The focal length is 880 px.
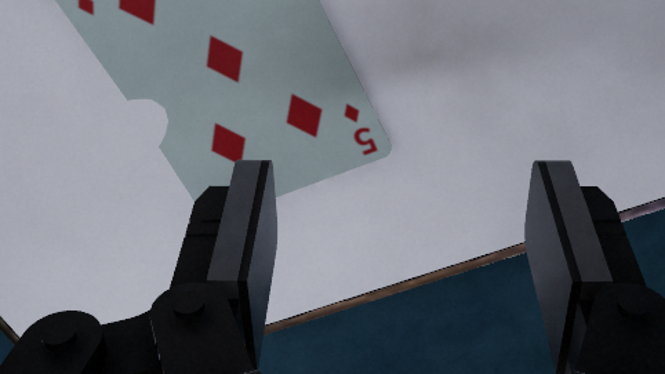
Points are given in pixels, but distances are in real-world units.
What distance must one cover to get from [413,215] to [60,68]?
10.0 centimetres

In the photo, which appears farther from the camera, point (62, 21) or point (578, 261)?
point (62, 21)

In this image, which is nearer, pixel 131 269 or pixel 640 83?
pixel 640 83

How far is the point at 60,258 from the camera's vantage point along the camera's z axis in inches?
10.08

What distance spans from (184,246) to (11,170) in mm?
102

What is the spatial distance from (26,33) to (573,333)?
14.7 centimetres

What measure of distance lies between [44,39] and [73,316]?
102mm

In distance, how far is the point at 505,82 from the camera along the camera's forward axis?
21.9 centimetres

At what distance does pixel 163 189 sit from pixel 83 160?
0.022 meters

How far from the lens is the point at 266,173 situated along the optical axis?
6.58 inches

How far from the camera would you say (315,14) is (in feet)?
0.685

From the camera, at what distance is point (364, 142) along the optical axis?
9.00 inches

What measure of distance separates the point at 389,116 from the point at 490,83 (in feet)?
0.088

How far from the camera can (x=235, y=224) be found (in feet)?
0.508

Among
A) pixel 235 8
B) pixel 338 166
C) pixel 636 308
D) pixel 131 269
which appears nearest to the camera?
pixel 636 308

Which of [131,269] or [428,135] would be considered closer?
[428,135]

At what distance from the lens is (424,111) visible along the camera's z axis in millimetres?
224

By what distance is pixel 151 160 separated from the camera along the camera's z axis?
0.236 meters

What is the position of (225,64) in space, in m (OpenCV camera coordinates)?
(-0.026, -0.030, 0.218)

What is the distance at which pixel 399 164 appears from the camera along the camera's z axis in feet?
0.768

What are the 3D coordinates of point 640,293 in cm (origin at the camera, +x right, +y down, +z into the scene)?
(4.8, 1.6, 13.5)

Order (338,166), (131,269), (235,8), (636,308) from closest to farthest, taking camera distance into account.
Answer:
(636,308)
(235,8)
(338,166)
(131,269)

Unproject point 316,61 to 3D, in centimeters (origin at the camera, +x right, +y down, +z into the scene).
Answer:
(-0.4, -3.1, 21.6)
